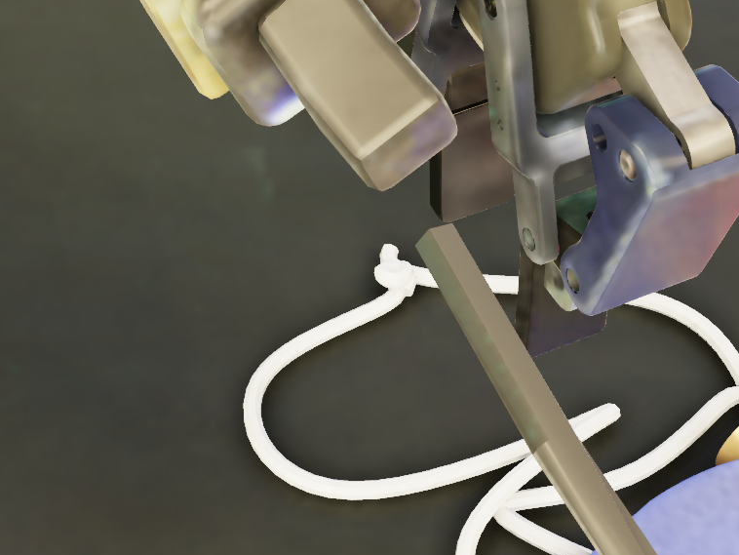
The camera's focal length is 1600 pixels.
Input: depth check: point (565, 306) vs point (201, 316), which is farther
Output: point (201, 316)
Input: From this vantage point, how far off is the white cord at (390, 270)?
Output: 509 millimetres
Input: What's the distance from my viewpoint to point (240, 408)?
Output: 490 millimetres
Input: Distance from camera to point (110, 168): does it exceed 270 millimetres? (Y/N)
Output: Y
